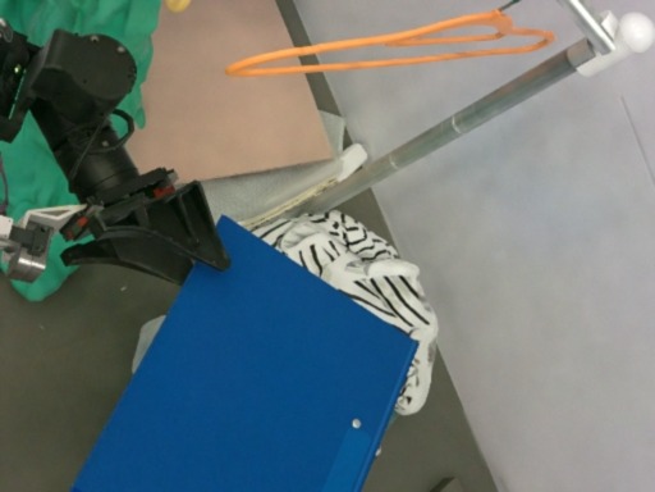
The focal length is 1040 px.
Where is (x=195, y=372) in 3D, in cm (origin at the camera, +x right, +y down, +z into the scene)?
(-11.3, 10.7, 88.2)

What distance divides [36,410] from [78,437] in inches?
2.13

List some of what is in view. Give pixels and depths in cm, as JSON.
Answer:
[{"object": "orange hanger", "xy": [239, 71], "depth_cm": 85.9}]

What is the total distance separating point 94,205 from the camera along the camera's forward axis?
0.83 metres

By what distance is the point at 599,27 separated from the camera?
0.86 m

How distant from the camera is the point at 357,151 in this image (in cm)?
139.8

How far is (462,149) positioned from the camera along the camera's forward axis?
1304mm

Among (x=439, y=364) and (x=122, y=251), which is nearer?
(x=122, y=251)

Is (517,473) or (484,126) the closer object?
(484,126)

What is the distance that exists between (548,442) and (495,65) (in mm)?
489

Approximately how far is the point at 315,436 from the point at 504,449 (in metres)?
0.56

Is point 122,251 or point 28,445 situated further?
point 28,445

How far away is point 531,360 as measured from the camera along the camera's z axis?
1322mm

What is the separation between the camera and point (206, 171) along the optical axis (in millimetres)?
1251

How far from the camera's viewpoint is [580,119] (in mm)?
1165

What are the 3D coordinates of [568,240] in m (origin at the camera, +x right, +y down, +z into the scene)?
(0.285, -0.007, 1.225)

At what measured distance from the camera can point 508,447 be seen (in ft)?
4.59

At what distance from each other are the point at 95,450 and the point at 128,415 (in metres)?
0.04
